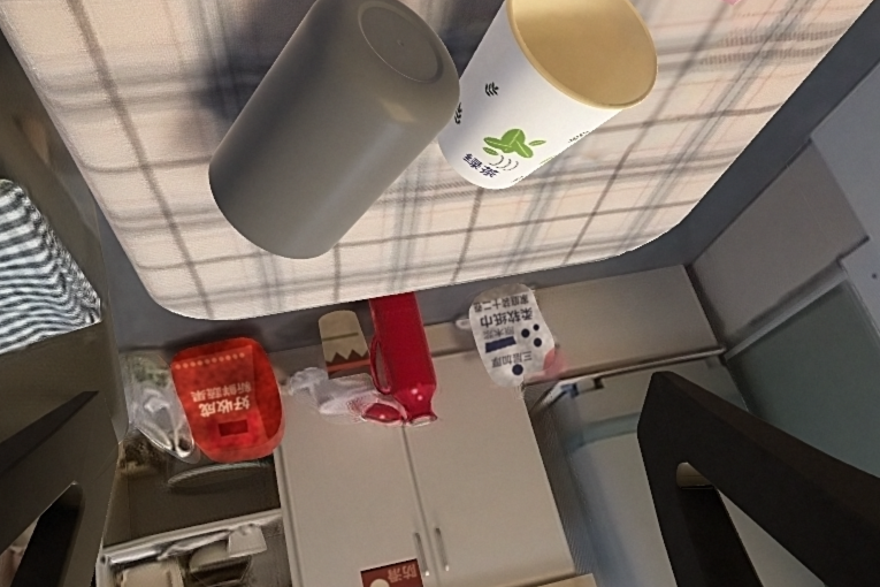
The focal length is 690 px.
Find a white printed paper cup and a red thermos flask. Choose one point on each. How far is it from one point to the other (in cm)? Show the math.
White printed paper cup: at (561, 16), depth ~ 31.0 cm
Red thermos flask: at (404, 349), depth ~ 164.8 cm
Difference in the image plane ~ 24.2 cm
Depth difference = 164.8 - 31.0 = 133.8 cm
Total distance = sqrt(difference in the image plane**2 + depth difference**2) = sqrt(24.2**2 + 133.8**2) = 136.0 cm
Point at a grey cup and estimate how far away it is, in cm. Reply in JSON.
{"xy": [330, 132], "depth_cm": 25.9}
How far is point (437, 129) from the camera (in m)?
0.267
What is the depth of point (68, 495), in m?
0.103
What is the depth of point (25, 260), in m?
0.731
